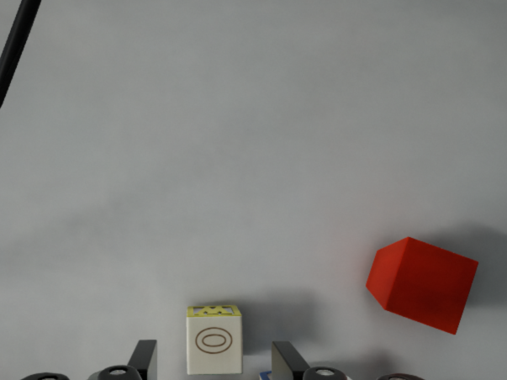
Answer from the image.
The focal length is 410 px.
To aim the arm at the cube near 207,326, jog it 0.1 centimeters left and 0.4 centimeters up.
The red block near 419,286 lies roughly 12.5 centimeters from the fingertips.
For the fingertips to be even with the spot at 284,145, the arm must advance 8.5 centimeters.
Ignoring sideways offset, the cube near 207,326 is ahead of the fingertips along the gripper's axis by 5.3 centimeters.
To line the gripper up with the spot at 284,145, it needs to move 4.7 centimeters right.
To aim directly at the spot at 284,145, the end effector must shift, in its own camera frame, up.
